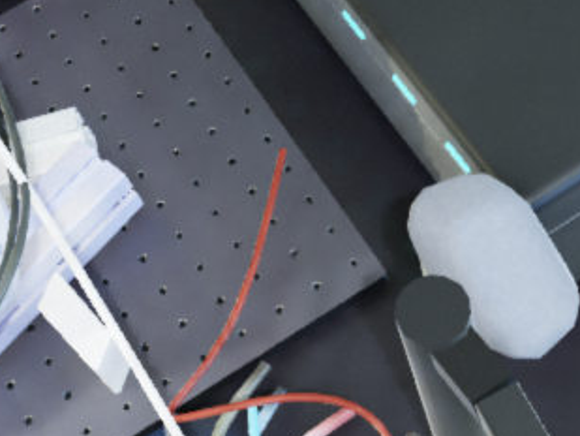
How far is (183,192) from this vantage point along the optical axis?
0.820 meters

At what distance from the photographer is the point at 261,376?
758 mm

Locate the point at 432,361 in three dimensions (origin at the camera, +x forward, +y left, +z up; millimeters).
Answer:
(529, -57, -57)

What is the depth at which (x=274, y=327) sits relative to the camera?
30.26 inches

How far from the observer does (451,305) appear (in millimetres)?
518

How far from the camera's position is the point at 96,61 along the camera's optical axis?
875 millimetres

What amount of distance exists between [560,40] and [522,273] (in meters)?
0.139

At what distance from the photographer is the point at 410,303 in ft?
1.712

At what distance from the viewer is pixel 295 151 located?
2.681 ft

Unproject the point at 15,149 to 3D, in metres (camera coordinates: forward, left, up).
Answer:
(0.750, 0.150, 0.037)

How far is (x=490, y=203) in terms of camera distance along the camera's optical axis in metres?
0.602

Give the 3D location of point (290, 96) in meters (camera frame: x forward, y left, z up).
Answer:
(0.848, 0.000, 0.076)

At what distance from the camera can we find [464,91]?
665 millimetres
